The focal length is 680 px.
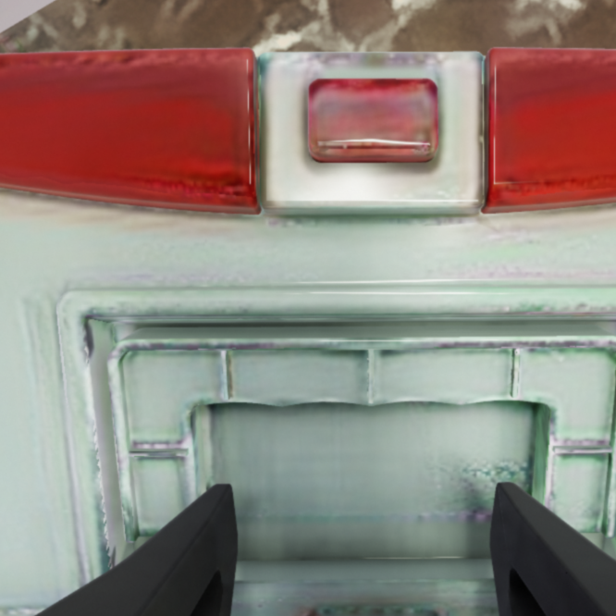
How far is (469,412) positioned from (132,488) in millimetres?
69

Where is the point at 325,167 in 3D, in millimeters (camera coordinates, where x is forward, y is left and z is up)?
(116, -3, 23)

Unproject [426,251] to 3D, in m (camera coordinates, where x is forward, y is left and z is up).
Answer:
(0.120, -0.021, 0.010)

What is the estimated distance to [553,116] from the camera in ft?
0.364

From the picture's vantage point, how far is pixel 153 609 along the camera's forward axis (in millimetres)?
74

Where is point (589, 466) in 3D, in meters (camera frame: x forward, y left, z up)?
(0.128, -0.055, -0.031)

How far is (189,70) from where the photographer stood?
0.115 meters

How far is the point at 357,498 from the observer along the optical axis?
142 mm

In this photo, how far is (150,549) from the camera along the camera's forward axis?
0.087 metres

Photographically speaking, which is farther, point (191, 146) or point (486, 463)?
point (486, 463)

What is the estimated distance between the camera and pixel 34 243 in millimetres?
126

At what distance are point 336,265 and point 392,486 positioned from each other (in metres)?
0.051

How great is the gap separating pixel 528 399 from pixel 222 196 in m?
0.067

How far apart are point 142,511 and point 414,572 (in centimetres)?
5.6

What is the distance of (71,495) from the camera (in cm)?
13.2

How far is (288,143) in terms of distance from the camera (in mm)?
117

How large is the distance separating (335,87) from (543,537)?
75 mm

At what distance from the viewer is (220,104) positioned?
114mm

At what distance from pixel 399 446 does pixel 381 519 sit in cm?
1.7

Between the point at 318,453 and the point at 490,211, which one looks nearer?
the point at 490,211
